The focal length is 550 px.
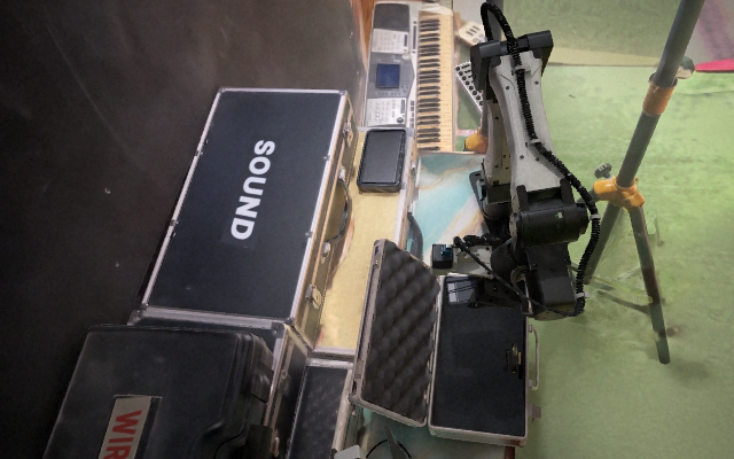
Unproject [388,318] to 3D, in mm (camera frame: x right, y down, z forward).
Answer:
(33, 137, 853)

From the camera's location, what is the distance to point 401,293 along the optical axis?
899 mm

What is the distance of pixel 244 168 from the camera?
0.993 meters

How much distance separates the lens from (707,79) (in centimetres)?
206.2

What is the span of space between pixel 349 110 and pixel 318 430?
1.905 ft

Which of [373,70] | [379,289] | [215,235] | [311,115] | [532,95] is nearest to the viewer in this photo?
[532,95]

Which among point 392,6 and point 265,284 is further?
point 392,6

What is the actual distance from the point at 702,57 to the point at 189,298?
2.057m

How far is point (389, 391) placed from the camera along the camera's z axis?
2.694 ft

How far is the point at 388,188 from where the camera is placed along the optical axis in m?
1.054

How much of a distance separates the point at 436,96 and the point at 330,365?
153.1 centimetres

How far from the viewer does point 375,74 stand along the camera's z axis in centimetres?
224.6

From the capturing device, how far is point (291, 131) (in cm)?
102.1

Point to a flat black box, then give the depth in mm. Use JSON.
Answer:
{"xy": [393, 147], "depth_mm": 1095}

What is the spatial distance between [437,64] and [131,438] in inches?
77.33

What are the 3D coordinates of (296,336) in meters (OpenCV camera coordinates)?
(-0.109, 0.165, 0.853)

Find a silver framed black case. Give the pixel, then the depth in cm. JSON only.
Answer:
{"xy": [463, 398], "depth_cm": 92.2}

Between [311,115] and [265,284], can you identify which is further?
[311,115]

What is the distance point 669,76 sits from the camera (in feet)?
3.300
